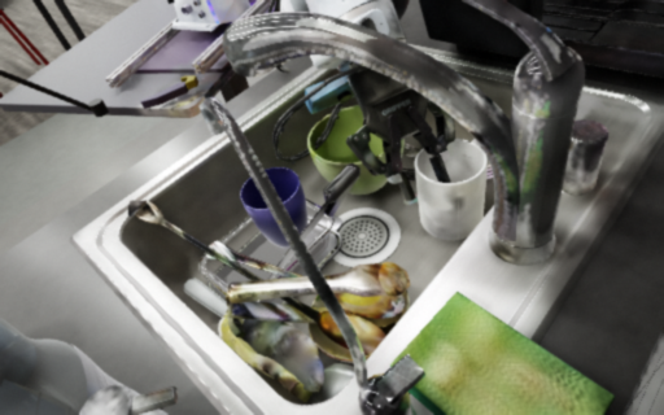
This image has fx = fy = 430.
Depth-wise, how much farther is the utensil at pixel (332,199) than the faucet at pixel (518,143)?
About 10.1 in
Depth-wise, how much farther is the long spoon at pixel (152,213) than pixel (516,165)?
About 8.7 in
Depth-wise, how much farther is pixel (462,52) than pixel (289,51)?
About 12.5 in
